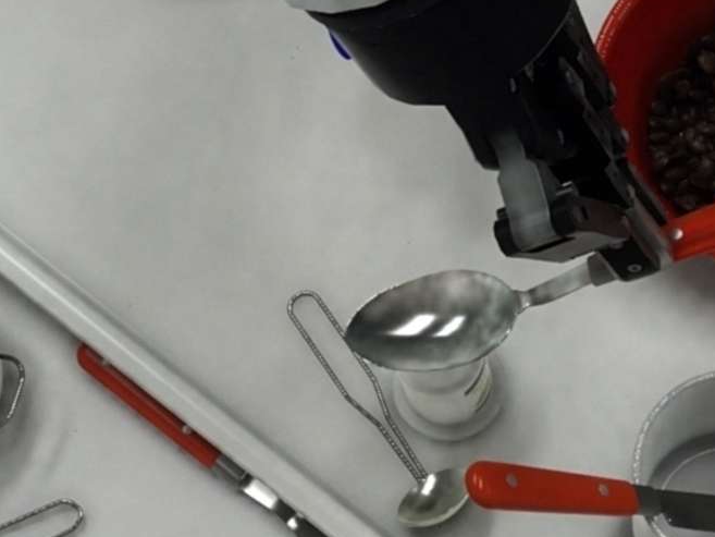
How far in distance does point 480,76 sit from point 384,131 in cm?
34.9

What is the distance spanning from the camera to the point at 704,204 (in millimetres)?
874

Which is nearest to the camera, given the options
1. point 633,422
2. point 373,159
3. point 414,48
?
point 414,48

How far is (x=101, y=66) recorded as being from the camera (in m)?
0.95

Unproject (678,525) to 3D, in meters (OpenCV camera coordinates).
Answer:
(0.123, 0.098, 0.745)

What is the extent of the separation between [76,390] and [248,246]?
0.334ft

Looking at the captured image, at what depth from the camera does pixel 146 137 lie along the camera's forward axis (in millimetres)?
931

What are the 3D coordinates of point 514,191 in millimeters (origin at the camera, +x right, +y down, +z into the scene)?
(47, -23, 586)

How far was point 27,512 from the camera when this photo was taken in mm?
883

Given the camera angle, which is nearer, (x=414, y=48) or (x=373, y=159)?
(x=414, y=48)

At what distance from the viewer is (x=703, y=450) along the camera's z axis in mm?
839

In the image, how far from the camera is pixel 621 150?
0.65m

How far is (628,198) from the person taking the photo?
64.0 cm

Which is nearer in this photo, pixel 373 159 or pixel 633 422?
pixel 633 422

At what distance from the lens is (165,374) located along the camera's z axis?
86.4cm

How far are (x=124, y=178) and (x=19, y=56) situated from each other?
86 mm

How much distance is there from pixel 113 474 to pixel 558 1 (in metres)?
0.40
